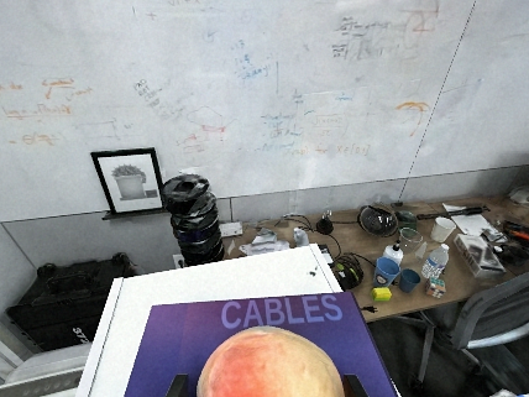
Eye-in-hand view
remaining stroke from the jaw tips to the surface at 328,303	2.4 in
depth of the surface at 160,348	7.0 in
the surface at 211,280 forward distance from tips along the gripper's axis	8.0 in
